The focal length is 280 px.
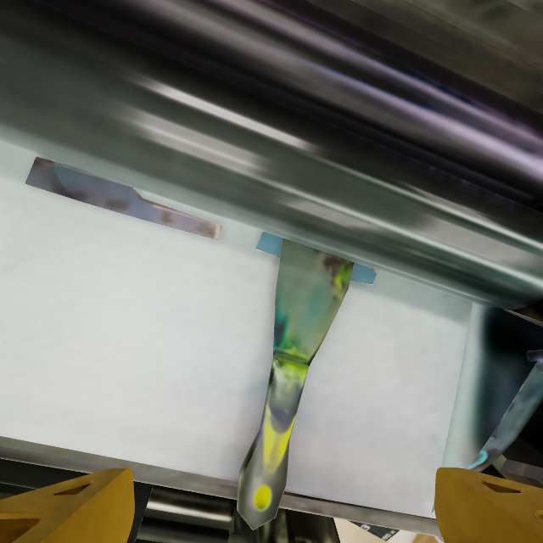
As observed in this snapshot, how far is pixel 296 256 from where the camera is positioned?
0.751ft

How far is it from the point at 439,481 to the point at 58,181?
10.35 inches

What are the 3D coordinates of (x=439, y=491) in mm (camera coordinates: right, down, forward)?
(39, 52, 67)

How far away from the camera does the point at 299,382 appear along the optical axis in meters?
0.20

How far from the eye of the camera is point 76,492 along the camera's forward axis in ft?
0.18

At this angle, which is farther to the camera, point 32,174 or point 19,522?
point 32,174

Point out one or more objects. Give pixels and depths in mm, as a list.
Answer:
- putty knife (312, 277): 229 mm
- long flat blade (93, 186): 208 mm

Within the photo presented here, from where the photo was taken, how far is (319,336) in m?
0.22

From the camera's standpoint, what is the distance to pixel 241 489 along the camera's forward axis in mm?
190

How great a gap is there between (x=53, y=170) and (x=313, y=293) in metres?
0.21

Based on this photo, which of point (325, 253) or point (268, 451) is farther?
point (325, 253)

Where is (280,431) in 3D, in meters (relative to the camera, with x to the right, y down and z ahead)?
(0.006, 0.110, 0.195)

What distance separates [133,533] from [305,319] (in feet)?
0.88

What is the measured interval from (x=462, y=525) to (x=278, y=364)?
150 mm

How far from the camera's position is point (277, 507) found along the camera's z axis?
0.19 metres

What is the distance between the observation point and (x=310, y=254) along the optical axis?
0.23 m

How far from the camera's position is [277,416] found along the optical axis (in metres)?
0.20
